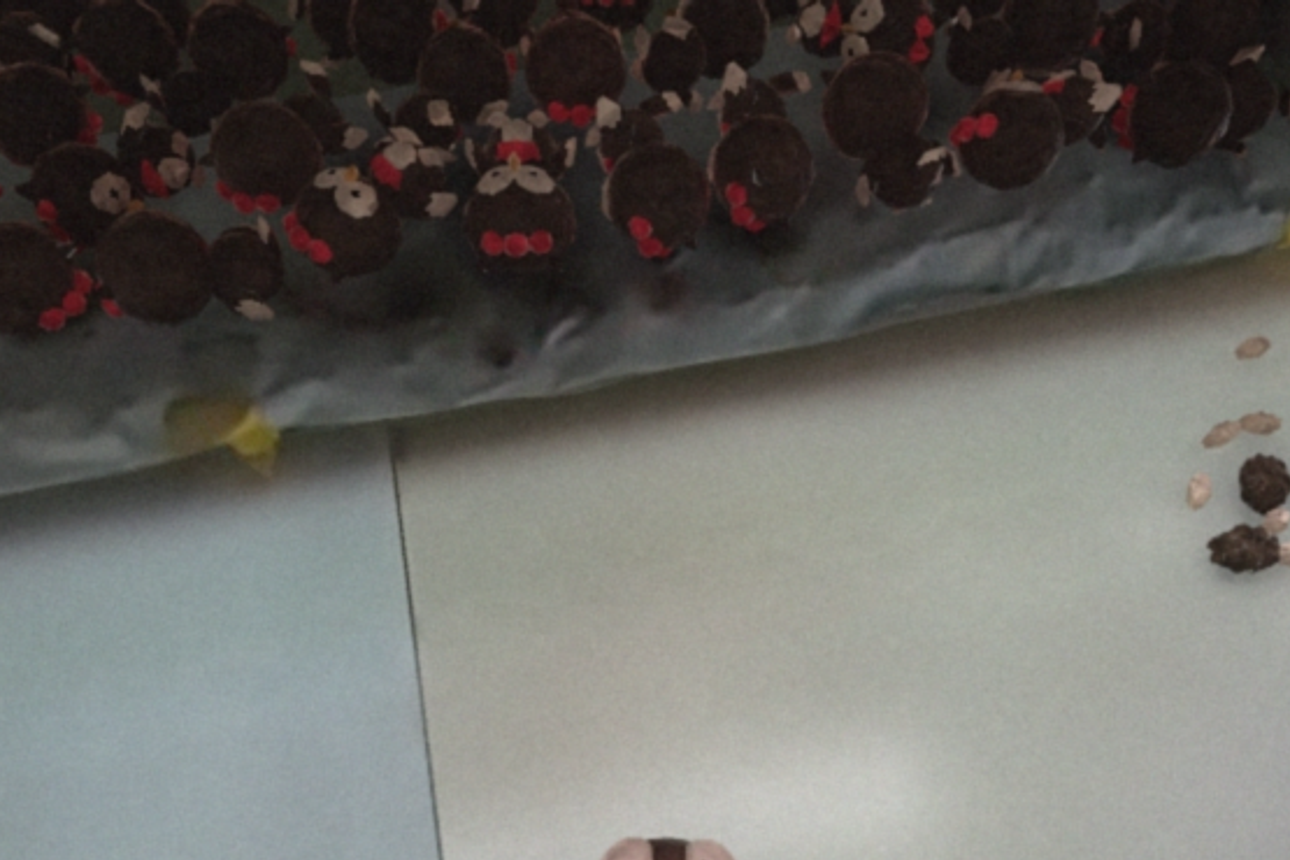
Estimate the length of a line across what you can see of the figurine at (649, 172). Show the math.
Physical size ~ 3.3 cm
Opposite edges: (634, 107), (668, 253)
Size in the image = sqrt((668 - 634)**2 + (253 - 107)**2) = 150 px
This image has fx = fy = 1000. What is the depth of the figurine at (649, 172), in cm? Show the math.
Distance from the camera = focal length * physical size / size in the image = 1000 * 3.3 / 150 = 22.0 cm
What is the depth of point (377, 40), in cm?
23.6
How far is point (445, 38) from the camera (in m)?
0.227
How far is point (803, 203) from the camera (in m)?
0.224
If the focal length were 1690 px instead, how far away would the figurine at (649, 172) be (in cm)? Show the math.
Distance from the camera = focal length * physical size / size in the image = 1690 * 3.3 / 150 = 37.2 cm
